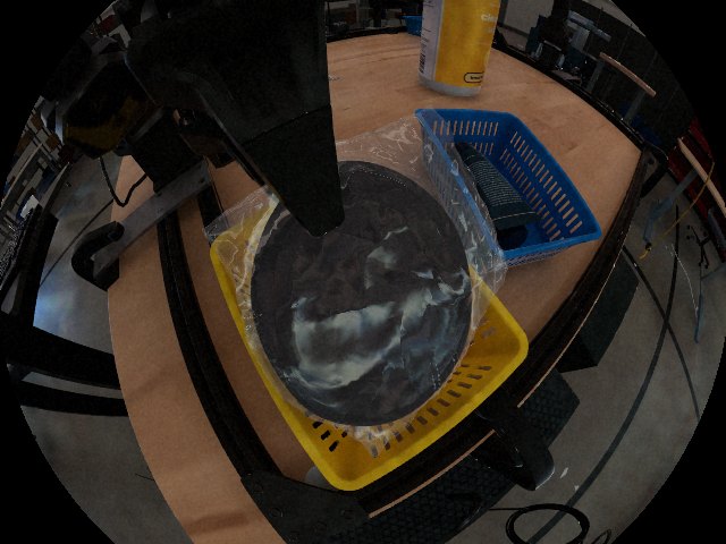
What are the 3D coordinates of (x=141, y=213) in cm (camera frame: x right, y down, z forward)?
(-24.4, -6.4, 19.9)

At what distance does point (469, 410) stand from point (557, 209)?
18.4 cm

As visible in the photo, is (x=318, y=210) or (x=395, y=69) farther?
(x=395, y=69)

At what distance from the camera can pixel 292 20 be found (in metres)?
0.046

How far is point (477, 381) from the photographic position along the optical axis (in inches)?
4.23

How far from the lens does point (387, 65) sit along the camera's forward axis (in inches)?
14.47

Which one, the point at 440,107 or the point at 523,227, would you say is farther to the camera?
the point at 440,107

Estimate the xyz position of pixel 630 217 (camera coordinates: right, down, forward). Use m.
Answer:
(0.336, -0.069, 0.186)

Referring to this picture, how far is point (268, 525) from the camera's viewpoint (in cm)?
10.7

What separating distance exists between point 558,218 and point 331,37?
68.0cm

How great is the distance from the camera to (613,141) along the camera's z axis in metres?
0.298

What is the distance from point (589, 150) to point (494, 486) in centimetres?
60.6

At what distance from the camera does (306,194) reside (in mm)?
67

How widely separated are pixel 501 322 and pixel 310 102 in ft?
0.402

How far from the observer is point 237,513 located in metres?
0.109

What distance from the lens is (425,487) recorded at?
30.8cm

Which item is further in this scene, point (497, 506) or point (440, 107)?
point (497, 506)
